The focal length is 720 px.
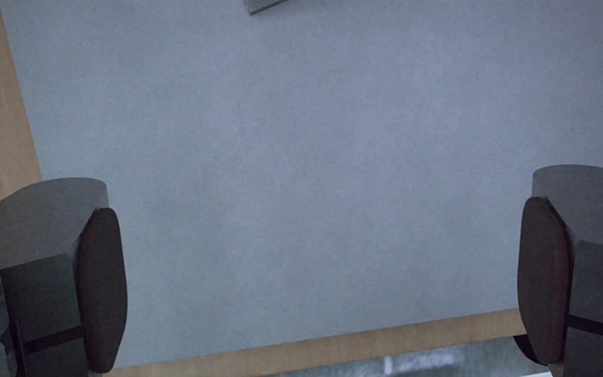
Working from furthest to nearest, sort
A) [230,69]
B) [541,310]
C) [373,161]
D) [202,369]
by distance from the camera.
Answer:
[202,369] → [373,161] → [230,69] → [541,310]

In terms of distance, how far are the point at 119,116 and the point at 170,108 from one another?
0.02m

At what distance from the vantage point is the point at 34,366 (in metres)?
0.13

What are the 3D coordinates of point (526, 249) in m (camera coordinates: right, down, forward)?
(0.049, 0.013, 0.157)

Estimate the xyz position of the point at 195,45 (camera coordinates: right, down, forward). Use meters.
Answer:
(-0.049, -0.066, 0.330)

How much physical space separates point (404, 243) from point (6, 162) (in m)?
0.21

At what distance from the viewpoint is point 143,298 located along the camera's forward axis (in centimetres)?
37.5

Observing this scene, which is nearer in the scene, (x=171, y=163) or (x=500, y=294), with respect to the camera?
(x=171, y=163)

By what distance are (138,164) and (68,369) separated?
0.719ft

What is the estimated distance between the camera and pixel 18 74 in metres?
0.32

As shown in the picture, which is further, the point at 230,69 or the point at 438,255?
the point at 438,255

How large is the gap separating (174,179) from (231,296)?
72 millimetres

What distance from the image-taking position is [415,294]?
1.308ft

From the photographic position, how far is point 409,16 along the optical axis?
0.34 m

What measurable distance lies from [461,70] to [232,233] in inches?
5.57

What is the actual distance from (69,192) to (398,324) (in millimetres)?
277

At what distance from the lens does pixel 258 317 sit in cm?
38.9

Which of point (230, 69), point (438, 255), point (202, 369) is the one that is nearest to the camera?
point (230, 69)

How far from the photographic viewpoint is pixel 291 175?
0.36 metres

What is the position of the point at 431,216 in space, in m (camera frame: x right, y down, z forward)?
(0.069, 0.015, 0.382)

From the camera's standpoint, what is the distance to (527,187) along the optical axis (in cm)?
38.4

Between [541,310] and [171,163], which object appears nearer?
[541,310]

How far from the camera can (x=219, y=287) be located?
14.91 inches
